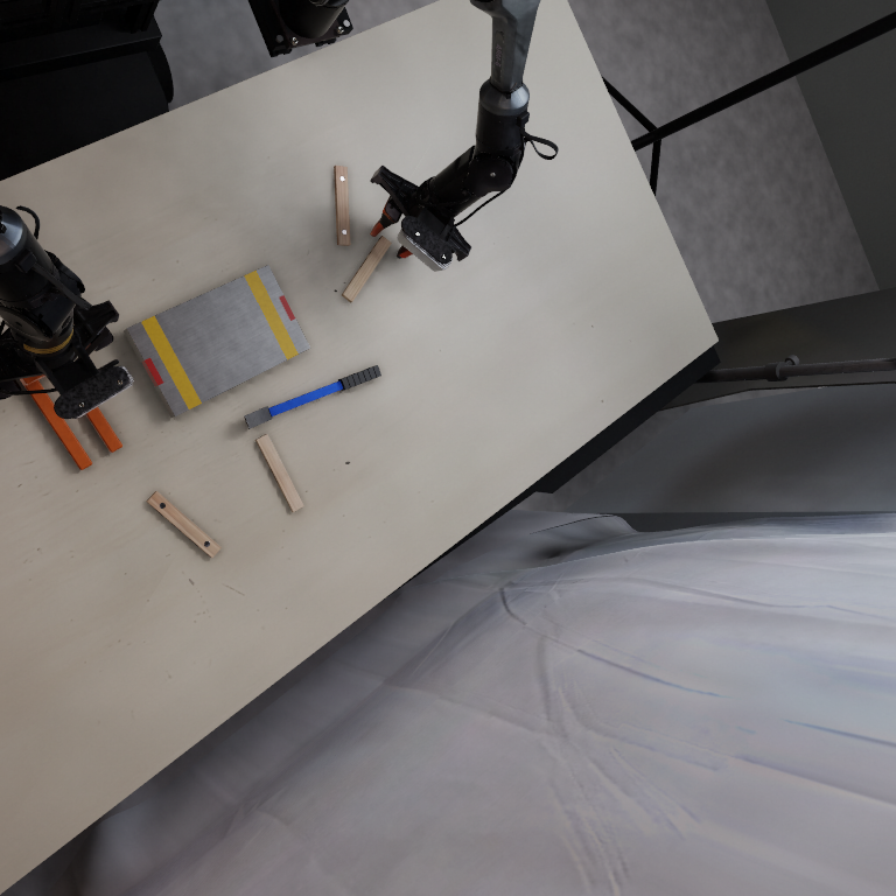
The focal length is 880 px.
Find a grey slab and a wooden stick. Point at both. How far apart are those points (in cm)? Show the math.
Grey slab: pixel (223, 341), depth ≈ 111.5 cm
Wooden stick: pixel (340, 202), depth ≈ 121.5 cm
Gap across the image ≈ 24.5 cm
Depth gap = 121.5 - 111.5 = 10.0 cm
Total distance = sqrt(gap across the image^2 + depth gap^2) = sqrt(24.5^2 + 10.0^2) = 26.5 cm
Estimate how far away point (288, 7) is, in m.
1.122
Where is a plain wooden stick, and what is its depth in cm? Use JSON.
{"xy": [352, 288], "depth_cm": 122.1}
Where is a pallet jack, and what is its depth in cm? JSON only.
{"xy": [74, 446], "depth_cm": 103.8}
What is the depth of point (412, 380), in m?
1.271
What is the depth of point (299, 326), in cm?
116.4
